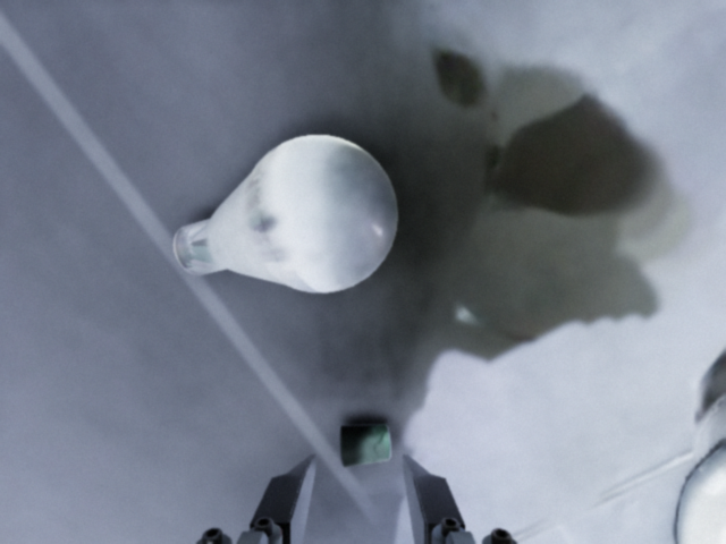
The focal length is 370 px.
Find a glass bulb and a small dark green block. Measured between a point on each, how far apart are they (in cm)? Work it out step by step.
Glass bulb: pixel (331, 212), depth ≈ 11.1 cm
Small dark green block: pixel (364, 450), depth ≈ 17.9 cm
Difference across the image ≈ 10.5 cm
Depth difference = 17.9 - 11.1 = 6.8 cm
Distance = √(difference across the image² + depth difference²) = √(10.5² + 6.8²) = 12.5 cm
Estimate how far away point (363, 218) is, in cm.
11.5
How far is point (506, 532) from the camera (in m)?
0.098
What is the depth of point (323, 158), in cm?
11.4
